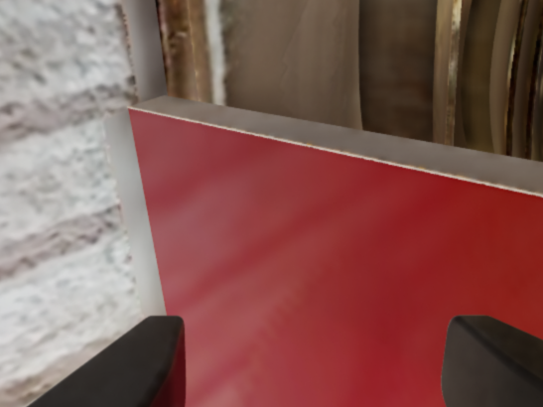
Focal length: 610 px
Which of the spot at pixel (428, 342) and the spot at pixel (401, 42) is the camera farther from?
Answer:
spot at pixel (401, 42)
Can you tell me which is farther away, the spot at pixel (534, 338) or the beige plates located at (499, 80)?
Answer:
beige plates located at (499, 80)
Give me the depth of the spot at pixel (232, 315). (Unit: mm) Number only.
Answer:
233
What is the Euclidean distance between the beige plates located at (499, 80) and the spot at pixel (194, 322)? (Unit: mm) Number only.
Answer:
163
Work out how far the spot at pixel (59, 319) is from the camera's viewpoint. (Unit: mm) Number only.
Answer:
282
